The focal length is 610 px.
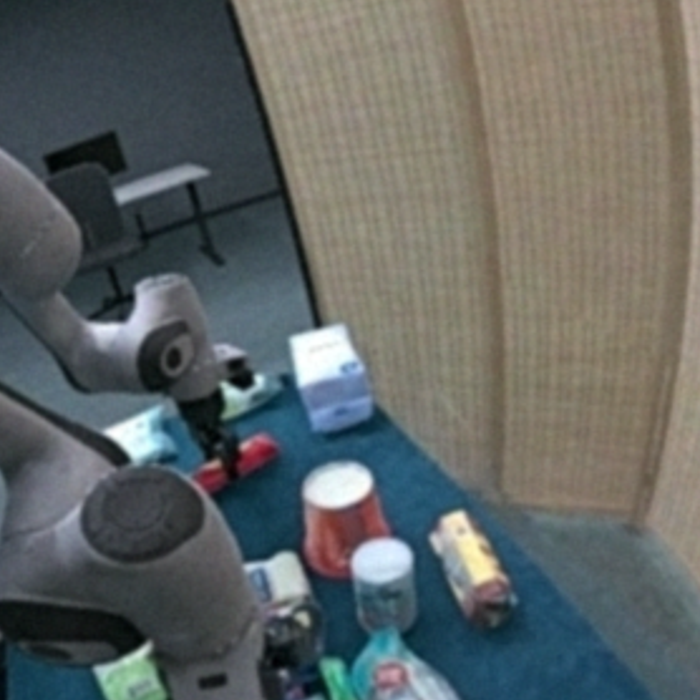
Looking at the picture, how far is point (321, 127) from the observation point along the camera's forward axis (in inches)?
59.43

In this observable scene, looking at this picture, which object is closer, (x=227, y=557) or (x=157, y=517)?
(x=157, y=517)

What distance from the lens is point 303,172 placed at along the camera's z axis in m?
1.594

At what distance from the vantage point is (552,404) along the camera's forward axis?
165.2cm

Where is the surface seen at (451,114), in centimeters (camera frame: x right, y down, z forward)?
(26.2, -55.8, 138.0)

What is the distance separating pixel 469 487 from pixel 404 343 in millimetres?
534

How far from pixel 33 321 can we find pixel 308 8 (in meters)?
1.096

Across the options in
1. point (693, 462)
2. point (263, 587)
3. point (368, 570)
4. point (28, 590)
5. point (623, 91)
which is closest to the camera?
point (28, 590)

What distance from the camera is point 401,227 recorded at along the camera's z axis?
157.9 cm

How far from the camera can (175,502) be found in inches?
12.59

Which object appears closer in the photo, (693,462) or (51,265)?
(51,265)

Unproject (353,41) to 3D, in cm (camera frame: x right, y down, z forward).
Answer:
(4.5, -74.6, 136.2)

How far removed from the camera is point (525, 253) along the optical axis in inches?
58.37

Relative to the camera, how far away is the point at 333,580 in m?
0.753

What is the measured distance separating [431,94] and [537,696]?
4.114ft

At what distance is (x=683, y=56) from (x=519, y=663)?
118.6 centimetres

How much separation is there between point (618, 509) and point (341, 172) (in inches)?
49.33

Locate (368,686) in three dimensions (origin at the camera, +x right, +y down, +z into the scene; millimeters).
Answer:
(34, 344, 566)

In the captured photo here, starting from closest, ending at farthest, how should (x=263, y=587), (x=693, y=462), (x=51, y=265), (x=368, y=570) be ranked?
(x=51, y=265), (x=368, y=570), (x=263, y=587), (x=693, y=462)

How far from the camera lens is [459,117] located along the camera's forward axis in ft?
4.512

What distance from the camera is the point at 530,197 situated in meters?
1.407

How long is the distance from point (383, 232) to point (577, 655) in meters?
1.202

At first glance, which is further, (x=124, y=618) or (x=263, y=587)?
(x=263, y=587)
